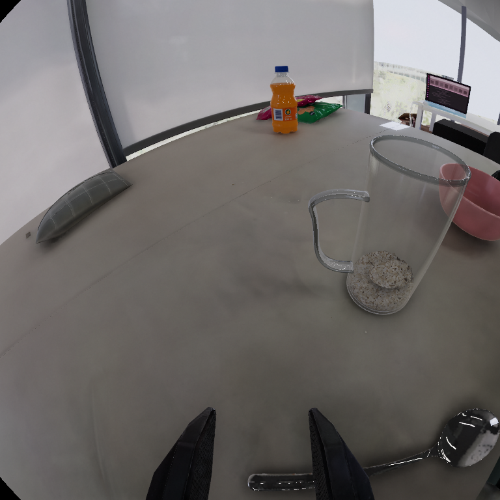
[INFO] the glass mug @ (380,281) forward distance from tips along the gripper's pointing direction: 76 mm
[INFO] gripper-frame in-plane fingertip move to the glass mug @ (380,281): Right 78 mm, up 31 mm
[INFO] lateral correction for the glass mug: Right 78 mm
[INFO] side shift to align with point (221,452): Left 30 mm
